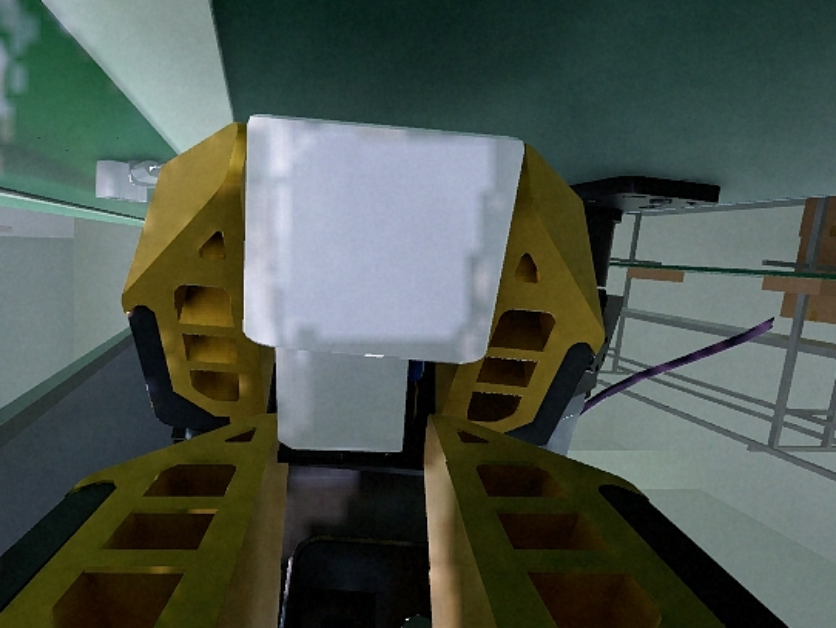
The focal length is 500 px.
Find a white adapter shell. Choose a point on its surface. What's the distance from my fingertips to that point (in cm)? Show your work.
Where the fingertips would meet: at (356, 429), depth ≈ 9.9 cm
White adapter shell: at (346, 216), depth ≈ 6.6 cm
Ahead = object depth − fingertip depth = 6.6 − 9.9 = -3.3 cm
Right of the fingertips ≈ -0.2 cm
Down from the fingertips ≈ -3.5 cm
Distance = √(ahead² + right² + down²) = √((-3.3)² + (-0.2)² + (-3.5)²) = 4.8 cm
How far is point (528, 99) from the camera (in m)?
0.173
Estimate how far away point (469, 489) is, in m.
0.067
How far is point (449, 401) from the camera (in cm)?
10.8
